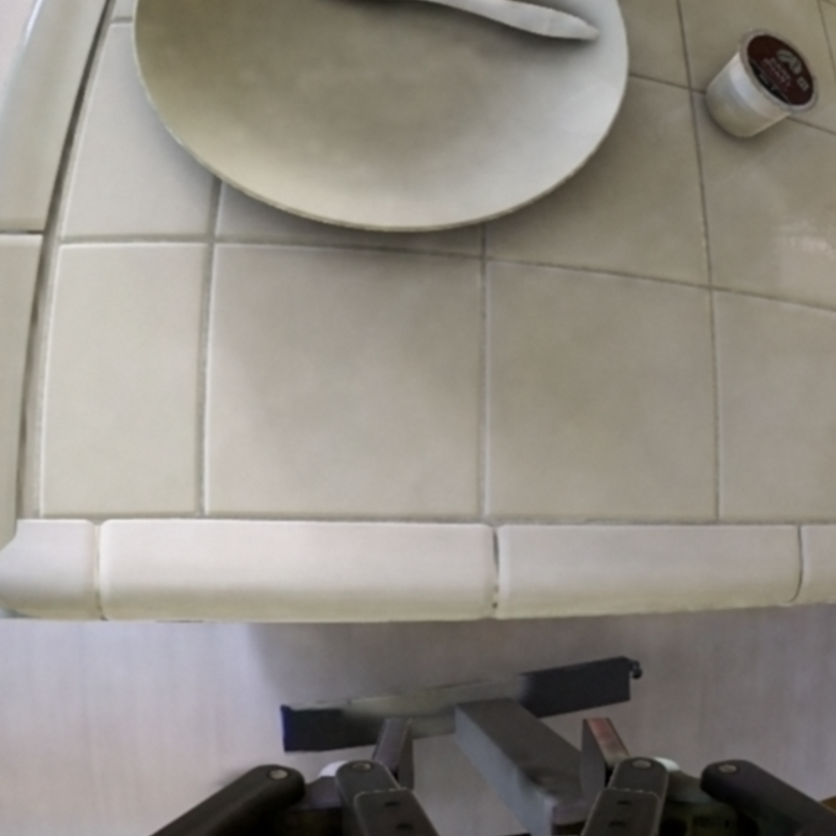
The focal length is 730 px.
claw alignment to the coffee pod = right 12.8cm and up 25.4cm
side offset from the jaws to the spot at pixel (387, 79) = left 4.6cm
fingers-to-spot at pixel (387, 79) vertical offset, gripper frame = up 24.7cm
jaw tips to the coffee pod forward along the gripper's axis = 10.5cm
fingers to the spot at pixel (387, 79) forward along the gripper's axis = 8.9cm
